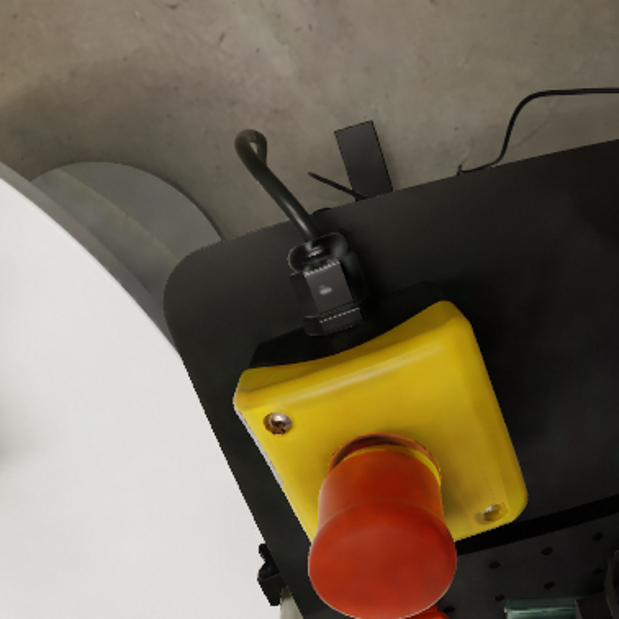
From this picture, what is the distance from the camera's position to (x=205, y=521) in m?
0.443

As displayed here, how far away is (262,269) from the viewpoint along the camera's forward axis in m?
0.211

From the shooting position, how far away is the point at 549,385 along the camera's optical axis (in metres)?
0.221

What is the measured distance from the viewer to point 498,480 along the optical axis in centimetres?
16.9

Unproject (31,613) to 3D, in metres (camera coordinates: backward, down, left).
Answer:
(-0.515, 0.318, 0.299)

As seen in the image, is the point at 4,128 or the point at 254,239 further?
the point at 4,128

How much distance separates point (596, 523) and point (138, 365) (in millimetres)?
304

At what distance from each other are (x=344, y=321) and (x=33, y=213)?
0.882ft

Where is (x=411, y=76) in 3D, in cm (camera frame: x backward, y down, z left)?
(-95.6, -40.8, -17.5)

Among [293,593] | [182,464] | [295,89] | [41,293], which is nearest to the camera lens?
[293,593]

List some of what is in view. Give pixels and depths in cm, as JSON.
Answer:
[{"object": "yellow emergency stop box", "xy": [408, 339], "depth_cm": 16.0}]

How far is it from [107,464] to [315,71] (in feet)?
2.543

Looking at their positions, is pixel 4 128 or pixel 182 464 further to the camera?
pixel 4 128

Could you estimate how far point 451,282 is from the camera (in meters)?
0.208

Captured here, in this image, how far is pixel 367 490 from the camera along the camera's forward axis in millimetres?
139

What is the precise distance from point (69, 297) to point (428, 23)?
0.814 m

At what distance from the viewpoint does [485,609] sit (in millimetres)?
253

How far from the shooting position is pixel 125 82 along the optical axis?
98.6 centimetres
